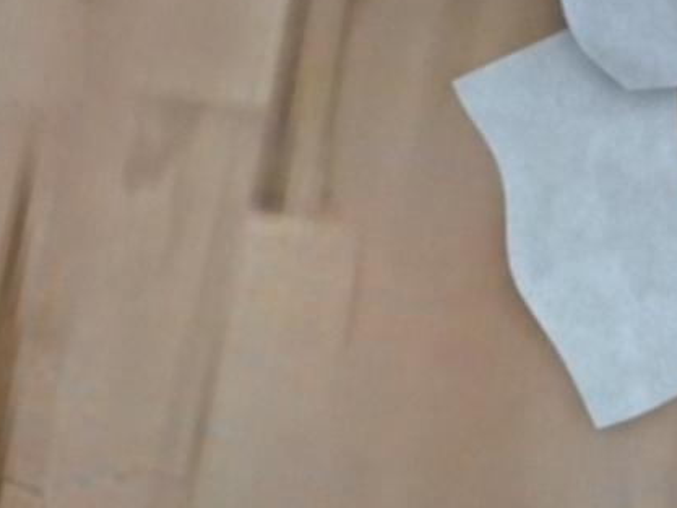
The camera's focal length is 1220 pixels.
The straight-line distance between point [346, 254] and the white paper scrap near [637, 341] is 3.3 in.
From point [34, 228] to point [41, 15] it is 2.6 in.
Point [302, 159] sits 13.9 in from the camera.
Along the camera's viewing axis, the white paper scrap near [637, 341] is 12.8 in out.
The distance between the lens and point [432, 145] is 13.6 in.
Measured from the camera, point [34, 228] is 14.4 in away.
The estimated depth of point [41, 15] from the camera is 14.7 in.
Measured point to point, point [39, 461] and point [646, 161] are 7.5 in apart.
